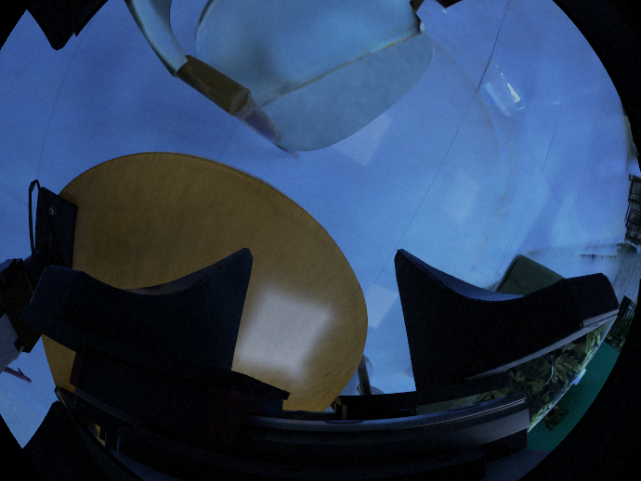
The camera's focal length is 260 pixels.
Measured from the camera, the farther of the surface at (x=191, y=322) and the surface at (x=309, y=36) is the surface at (x=309, y=36).
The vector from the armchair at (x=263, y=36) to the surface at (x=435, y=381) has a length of fifty-one centimetres.
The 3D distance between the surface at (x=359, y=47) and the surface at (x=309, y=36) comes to ten centimetres.
